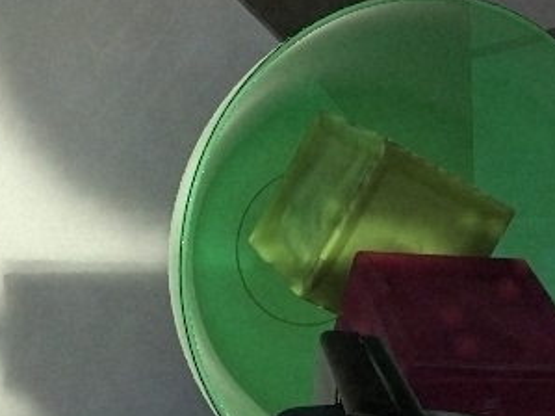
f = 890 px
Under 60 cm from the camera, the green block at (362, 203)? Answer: Yes
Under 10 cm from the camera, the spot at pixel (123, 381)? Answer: No
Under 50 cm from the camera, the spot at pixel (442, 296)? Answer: Yes
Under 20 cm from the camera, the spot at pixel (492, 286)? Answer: No
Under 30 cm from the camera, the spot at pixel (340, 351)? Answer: Yes
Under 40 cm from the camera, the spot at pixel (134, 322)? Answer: Yes
